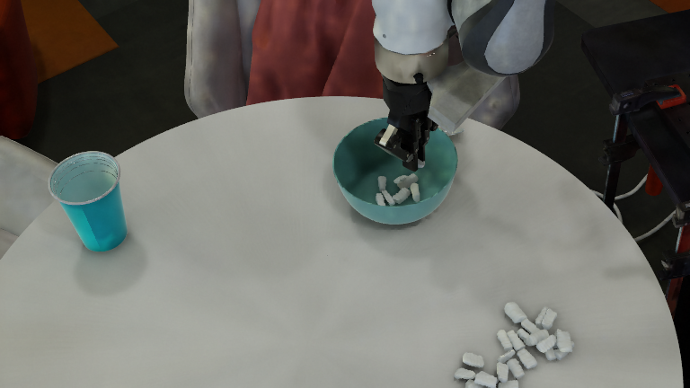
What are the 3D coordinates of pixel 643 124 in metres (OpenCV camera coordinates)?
(0.403, -0.094, 1.495)

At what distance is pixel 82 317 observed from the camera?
1.44 m

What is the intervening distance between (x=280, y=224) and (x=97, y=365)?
0.31 m

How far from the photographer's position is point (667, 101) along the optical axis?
148.9 centimetres

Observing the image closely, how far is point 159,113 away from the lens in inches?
110.12

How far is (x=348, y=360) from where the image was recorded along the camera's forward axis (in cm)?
136.7

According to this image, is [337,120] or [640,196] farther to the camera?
[640,196]

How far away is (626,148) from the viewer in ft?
5.07

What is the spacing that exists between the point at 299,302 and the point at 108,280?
0.863 ft

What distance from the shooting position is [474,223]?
150.3 cm

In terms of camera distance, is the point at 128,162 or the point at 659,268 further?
the point at 659,268

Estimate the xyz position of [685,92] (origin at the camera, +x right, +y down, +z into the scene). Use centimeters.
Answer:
(46.5, -13.9, 151.5)

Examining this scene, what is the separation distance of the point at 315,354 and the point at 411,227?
0.24 meters

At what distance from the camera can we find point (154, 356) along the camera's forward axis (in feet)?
4.57

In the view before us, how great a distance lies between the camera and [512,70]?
119.2 centimetres

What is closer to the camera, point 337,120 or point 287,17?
point 337,120

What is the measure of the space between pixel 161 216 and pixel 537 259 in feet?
1.71

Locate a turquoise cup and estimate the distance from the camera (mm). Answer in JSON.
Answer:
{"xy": [86, 194], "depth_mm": 1518}
